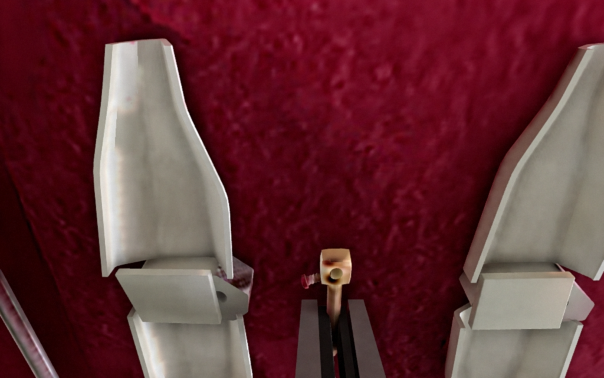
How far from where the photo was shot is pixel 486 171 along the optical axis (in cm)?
9.7

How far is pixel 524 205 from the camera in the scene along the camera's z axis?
0.096 metres

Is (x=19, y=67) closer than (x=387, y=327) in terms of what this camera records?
Yes

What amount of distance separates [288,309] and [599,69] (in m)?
0.096

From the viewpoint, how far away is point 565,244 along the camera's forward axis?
0.326 feet

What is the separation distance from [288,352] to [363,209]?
56 mm

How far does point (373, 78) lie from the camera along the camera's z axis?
0.087m

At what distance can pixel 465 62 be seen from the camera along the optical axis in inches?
3.38

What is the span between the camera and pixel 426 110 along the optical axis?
0.090m

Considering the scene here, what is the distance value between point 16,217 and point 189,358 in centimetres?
6.4

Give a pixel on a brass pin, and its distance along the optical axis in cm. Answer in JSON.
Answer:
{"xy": [331, 264], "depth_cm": 8.9}

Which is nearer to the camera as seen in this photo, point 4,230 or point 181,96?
point 181,96

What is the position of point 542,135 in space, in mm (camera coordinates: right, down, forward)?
(48, -11, 79)

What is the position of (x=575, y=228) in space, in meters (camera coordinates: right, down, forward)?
(0.068, 0.010, 0.096)

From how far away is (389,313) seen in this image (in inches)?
4.63

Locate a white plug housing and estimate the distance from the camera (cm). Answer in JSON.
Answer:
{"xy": [197, 293], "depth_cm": 9.7}

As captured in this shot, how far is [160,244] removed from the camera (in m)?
0.103

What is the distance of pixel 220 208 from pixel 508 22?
0.074m
